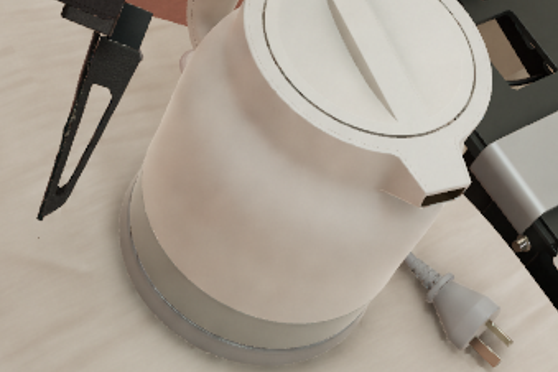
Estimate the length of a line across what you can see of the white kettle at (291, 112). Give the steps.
True span ≈ 13.8 cm
Edge pixels: (179, 80), (463, 161)
Span in the image = sqrt((463 - 179)^2 + (161 - 80)^2) = 295 px
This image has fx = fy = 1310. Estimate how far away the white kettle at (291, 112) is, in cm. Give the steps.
Distance = focal length * true span / span in the image = 1310 * 13.8 / 295 = 61.3 cm
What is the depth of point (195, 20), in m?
0.694
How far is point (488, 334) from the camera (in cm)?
74.4
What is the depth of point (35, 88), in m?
0.723
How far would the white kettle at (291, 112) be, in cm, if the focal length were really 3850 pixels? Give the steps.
Distance = focal length * true span / span in the image = 3850 * 13.8 / 295 = 180.1 cm
